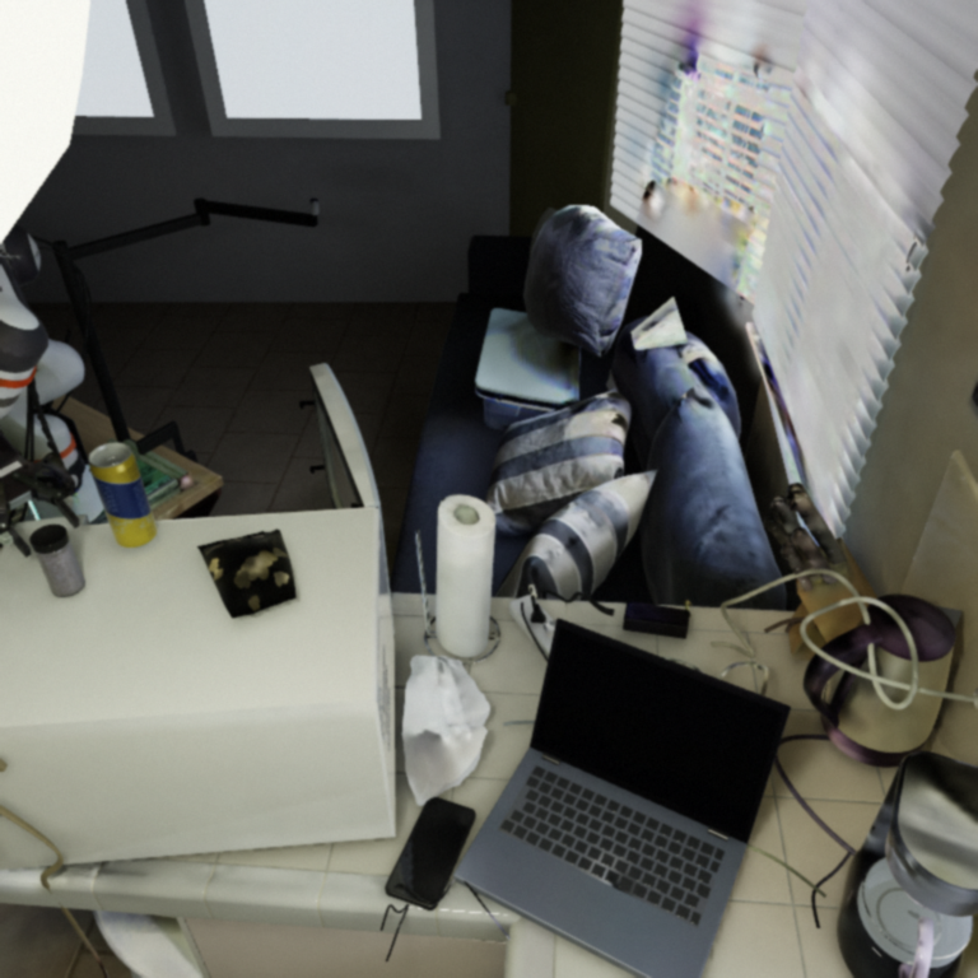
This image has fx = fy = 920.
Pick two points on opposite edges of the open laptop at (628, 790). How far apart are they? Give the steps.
Real size ≈ 37.1 cm
Edge pixels: (571, 942), (677, 663)
Size in the image = √((677 - 571)² + (942 - 663)²) = 298 px
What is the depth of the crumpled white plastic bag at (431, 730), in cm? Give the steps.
Real size ≈ 12.4 cm
Edge pixels: (402, 728), (485, 735)
Size in the image = √((485 - 402)² + (735 - 728)²) = 83 px
Depth = focal length · real size / size in the image = 920 · 12.4 / 83 = 137.4 cm
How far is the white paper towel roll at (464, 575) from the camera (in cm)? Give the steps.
Real size ≈ 8.7 cm
Edge pixels: (436, 574), (492, 576)
Size in the image = √((492 - 436)² + (576 - 574)²) = 56 px
Depth = focal length · real size / size in the image = 920 · 8.7 / 56 = 142.9 cm
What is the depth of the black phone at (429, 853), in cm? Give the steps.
Real size ≈ 14.9 cm
Edge pixels: (408, 902), (452, 802)
Size in the image = √((452 - 408)² + (902 - 802)²) = 109 px
Depth = focal length · real size / size in the image = 920 · 14.9 / 109 = 125.8 cm
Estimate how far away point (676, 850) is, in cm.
122.7
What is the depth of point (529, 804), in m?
1.284
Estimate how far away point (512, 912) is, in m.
1.179
